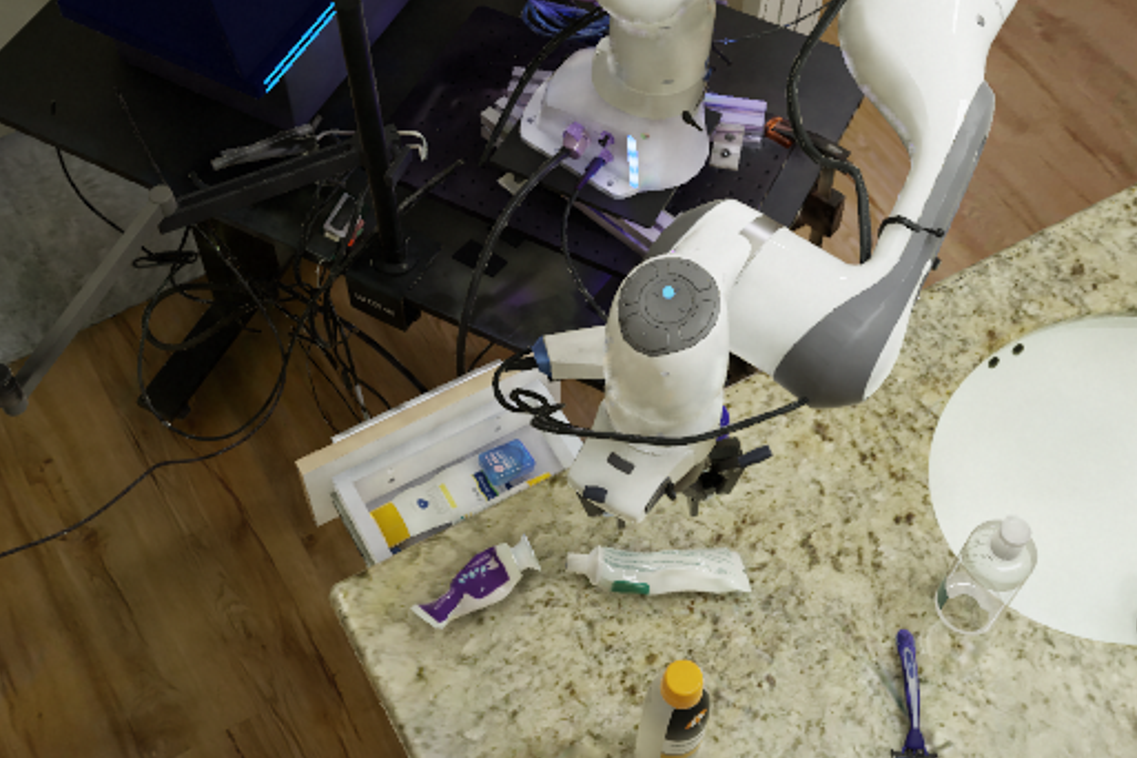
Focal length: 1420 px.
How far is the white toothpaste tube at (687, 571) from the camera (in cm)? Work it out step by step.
Actual size ≈ 14.7 cm
Edge pixels: (587, 570), (746, 572)
Size in the image = √((746 − 587)² + (572 − 570)²) = 159 px
Depth = focal length × actual size ÷ size in the image = 1420 × 14.7 ÷ 159 = 131.3 cm
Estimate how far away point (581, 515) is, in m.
1.353
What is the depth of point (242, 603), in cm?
220.6
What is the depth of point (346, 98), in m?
1.793
